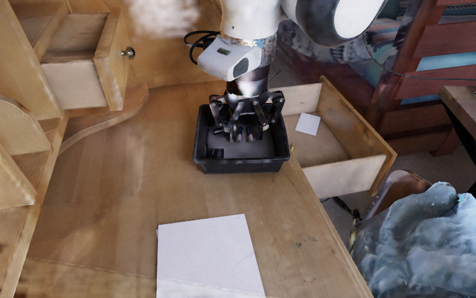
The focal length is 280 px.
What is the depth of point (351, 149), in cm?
77.2
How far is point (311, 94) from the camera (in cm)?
88.8
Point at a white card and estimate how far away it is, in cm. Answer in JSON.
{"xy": [309, 126], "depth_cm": 87.6}
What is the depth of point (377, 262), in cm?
44.7
